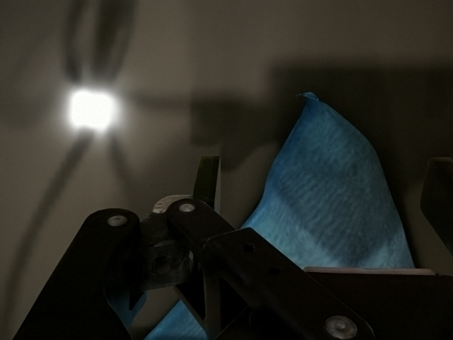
hand lateral shift for pixel (226, 182): 3.6 cm to the left.
hand lateral shift for pixel (236, 158): 3.2 cm to the left.
hand lateral shift for pixel (22, 164): 12.1 cm to the left.
